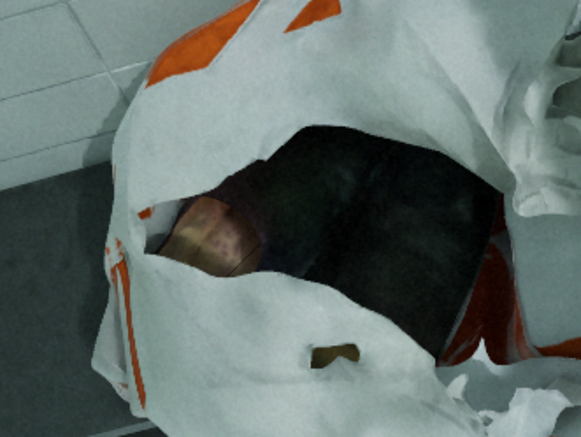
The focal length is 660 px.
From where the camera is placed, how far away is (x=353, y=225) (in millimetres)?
407

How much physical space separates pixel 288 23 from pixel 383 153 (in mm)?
121

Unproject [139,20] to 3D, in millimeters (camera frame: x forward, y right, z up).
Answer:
(399, -95, 125)

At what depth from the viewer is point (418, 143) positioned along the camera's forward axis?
0.343 metres

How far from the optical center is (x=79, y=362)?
1.569 ft

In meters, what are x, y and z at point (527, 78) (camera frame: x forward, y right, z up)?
(0.320, 0.113, 0.068)

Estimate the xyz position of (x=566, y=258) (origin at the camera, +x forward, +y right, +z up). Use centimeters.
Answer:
(37.0, 14.7, -2.0)

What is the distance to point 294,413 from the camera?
20.5 cm

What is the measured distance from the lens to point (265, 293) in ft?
0.728

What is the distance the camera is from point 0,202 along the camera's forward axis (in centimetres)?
53.3

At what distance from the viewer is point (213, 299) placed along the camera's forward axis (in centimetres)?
23.5

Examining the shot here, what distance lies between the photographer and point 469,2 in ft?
1.077

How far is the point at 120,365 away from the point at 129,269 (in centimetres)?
5.8

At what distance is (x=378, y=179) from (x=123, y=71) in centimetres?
18.8

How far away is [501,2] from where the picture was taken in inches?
12.80

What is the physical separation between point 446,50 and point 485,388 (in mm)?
177
